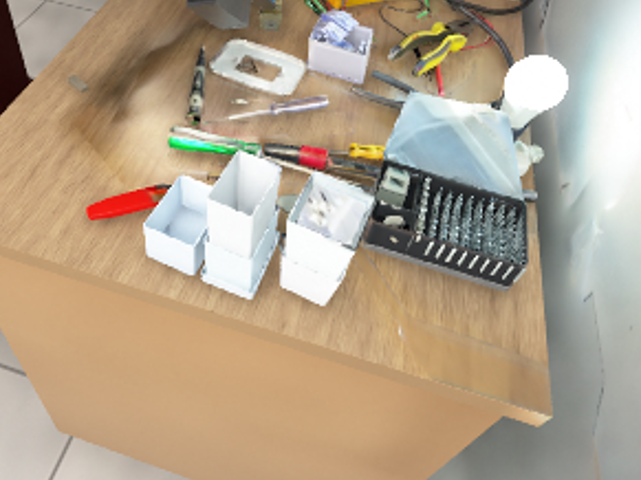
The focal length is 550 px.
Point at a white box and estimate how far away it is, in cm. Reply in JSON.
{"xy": [309, 243], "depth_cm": 50.0}
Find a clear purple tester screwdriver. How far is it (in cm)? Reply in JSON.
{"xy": [322, 104], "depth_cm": 73.4}
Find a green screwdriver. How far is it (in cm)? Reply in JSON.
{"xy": [199, 142], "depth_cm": 65.5}
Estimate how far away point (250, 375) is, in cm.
64.9
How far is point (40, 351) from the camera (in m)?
0.810
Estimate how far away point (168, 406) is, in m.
0.815
